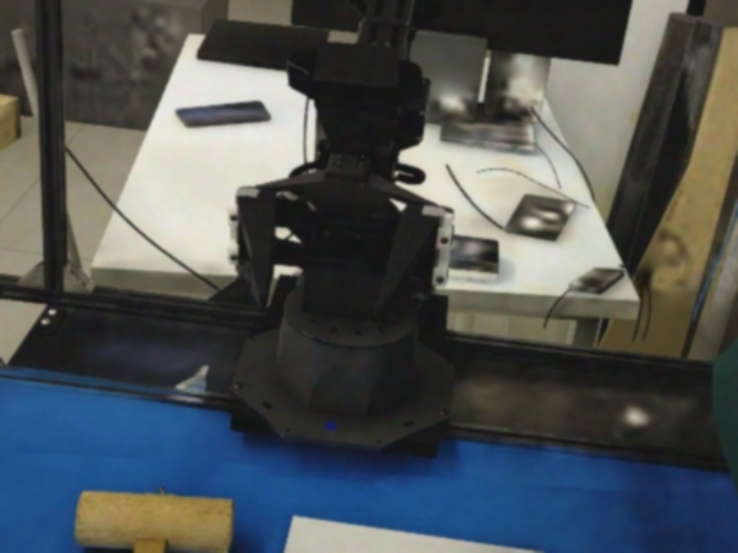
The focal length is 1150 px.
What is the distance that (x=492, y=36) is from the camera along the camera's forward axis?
1754 millimetres

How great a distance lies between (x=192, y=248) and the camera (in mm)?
1386

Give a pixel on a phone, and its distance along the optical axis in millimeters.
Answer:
(248,108), 1786 millimeters

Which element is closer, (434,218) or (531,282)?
(434,218)

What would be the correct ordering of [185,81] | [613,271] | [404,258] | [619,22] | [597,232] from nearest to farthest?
[404,258], [613,271], [597,232], [619,22], [185,81]

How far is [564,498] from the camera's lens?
100.5 centimetres

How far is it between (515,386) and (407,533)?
0.28m

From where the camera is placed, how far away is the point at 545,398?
3.749ft

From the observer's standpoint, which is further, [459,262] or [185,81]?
[185,81]

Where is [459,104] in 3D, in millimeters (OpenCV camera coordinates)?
(141, -270, 1798)

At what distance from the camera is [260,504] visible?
960 millimetres

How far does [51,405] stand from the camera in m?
1.04

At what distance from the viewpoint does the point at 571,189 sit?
5.425 feet

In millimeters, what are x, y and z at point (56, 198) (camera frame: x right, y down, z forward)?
(-311, -78, 1141)

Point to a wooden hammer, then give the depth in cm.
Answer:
(205, 532), 87.8 cm

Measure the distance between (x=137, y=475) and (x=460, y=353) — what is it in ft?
1.23

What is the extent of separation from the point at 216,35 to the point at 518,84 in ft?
1.93

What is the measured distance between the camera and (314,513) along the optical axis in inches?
37.68

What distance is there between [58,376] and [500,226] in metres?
0.67
